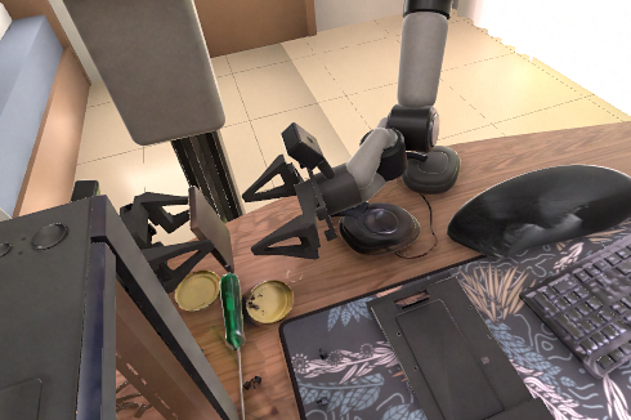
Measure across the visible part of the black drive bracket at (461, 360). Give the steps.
Actual span ≈ 13.2 cm
Endpoints: (408, 387), (498, 343)
Apparent span = √((498 - 408)² + (387 - 343)²) = 100 px
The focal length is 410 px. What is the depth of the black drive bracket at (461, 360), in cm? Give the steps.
Distance = focal length × actual span / apparent span = 410 × 13.2 / 100 = 54.1 cm
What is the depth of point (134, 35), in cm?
61.0
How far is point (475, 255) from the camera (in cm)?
64.2
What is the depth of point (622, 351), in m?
0.505
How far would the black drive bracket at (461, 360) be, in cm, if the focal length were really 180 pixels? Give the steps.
Distance = focal length × actual span / apparent span = 180 × 13.2 / 100 = 23.8 cm
